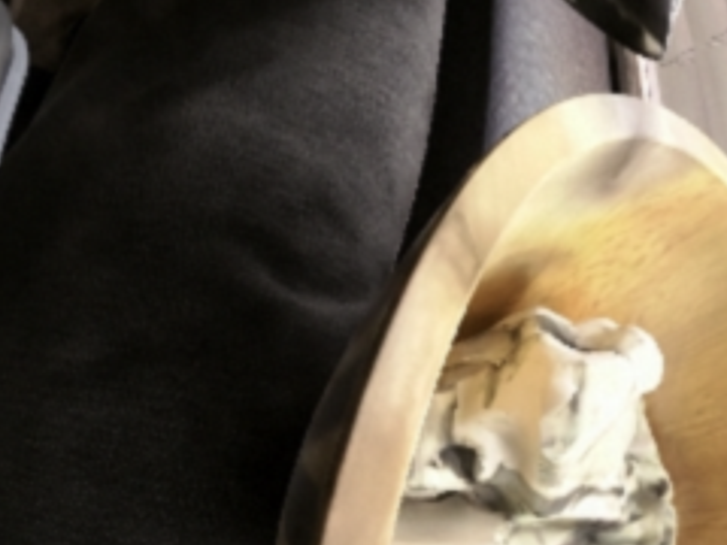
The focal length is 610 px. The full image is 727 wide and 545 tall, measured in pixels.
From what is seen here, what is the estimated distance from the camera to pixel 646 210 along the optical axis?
23.4 centimetres

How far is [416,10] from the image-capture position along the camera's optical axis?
342 millimetres

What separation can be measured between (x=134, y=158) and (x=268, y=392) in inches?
4.94

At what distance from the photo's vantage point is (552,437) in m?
0.164

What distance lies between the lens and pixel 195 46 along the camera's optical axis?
1.041 ft

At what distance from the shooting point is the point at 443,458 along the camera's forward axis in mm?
204

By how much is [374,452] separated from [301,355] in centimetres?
16.7

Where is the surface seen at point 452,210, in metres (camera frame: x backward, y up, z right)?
(-0.123, 0.013, 0.018)

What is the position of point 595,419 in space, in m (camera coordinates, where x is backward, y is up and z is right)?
(-0.168, -0.041, 0.070)

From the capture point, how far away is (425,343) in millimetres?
111

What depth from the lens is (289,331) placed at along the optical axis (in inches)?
10.31

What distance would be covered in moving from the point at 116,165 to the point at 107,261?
5.3 cm

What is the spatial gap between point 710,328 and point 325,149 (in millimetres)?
212

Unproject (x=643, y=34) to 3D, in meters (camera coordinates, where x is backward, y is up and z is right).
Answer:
(-0.185, 0.081, 0.099)

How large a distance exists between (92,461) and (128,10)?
37.2 centimetres

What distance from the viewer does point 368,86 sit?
318 mm

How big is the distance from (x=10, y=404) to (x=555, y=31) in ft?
1.510

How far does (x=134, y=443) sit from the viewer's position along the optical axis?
22.4 centimetres
